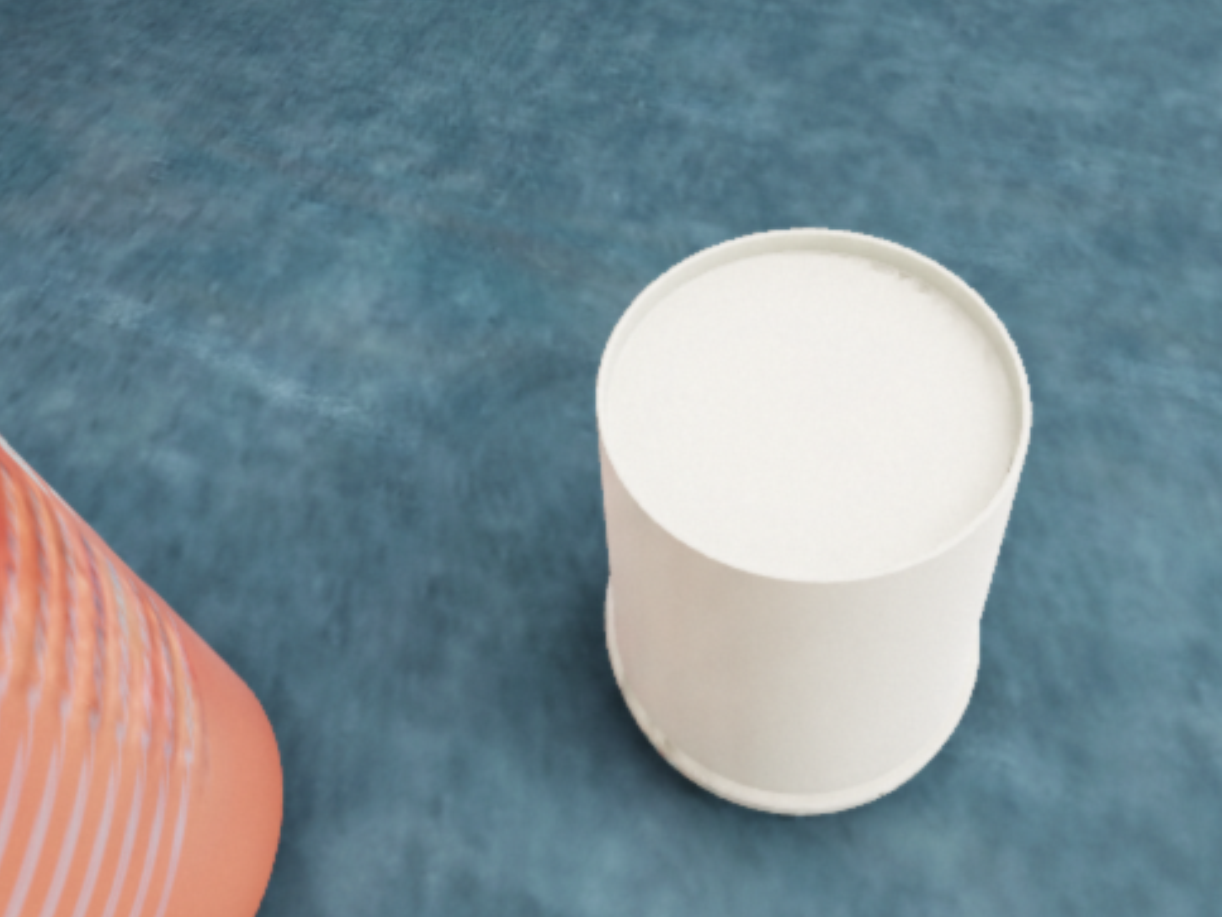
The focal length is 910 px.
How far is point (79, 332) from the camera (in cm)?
25.6
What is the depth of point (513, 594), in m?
0.20
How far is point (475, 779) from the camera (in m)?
0.18
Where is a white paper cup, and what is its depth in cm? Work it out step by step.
Position in the image: (766, 445)
Opposite edges: (606, 520), (1006, 520)
Size in the image = 1006 - 606 = 400 px
Real size ~ 5.0 cm
Depth = focal length * real size / size in the image = 910 * 5.0 / 400 = 11.4 cm
